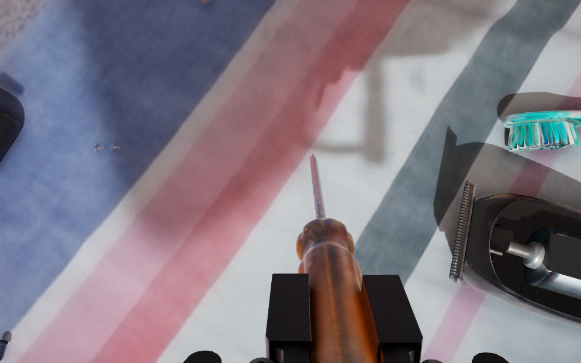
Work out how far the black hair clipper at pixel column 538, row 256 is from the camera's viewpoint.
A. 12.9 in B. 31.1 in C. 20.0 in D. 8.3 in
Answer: D
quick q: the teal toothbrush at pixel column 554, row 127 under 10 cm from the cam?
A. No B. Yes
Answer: A
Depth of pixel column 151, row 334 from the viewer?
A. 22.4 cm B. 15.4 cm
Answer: A
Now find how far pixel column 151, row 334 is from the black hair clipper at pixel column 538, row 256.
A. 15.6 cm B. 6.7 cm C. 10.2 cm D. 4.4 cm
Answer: A
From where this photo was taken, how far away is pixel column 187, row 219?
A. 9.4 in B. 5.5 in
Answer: A
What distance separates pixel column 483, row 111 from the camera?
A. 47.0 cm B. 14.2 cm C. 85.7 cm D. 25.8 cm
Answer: D
